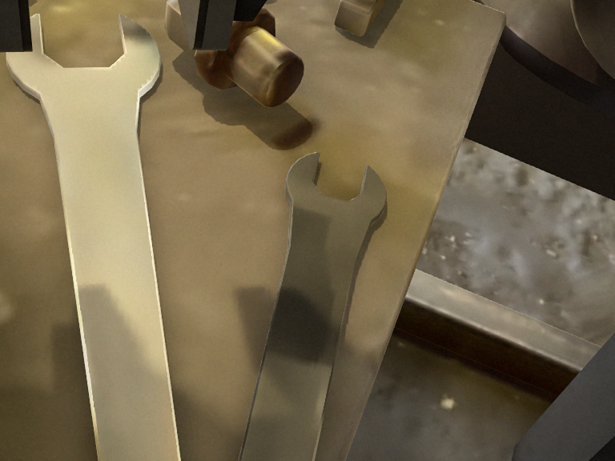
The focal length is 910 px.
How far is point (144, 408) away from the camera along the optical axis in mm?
192

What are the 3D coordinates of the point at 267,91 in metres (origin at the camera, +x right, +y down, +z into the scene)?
(-0.011, -0.037, 0.244)

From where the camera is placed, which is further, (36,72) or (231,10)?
(36,72)

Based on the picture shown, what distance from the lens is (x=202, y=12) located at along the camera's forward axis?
0.166 m

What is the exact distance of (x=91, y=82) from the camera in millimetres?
250

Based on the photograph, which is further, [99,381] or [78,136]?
[78,136]

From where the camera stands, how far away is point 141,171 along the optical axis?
23.4 cm

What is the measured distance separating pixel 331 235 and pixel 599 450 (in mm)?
656

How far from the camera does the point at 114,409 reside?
191mm

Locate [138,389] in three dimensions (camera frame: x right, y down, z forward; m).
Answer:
(-0.036, 0.034, 0.194)

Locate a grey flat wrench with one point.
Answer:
(122, 364)

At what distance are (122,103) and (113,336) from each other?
74 millimetres

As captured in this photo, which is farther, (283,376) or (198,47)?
(283,376)

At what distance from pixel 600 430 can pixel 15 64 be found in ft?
2.318

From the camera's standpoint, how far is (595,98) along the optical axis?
31.5 centimetres

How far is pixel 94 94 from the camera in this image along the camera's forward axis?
0.813 ft

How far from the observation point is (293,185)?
0.787 ft

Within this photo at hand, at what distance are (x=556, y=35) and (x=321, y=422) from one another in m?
0.176
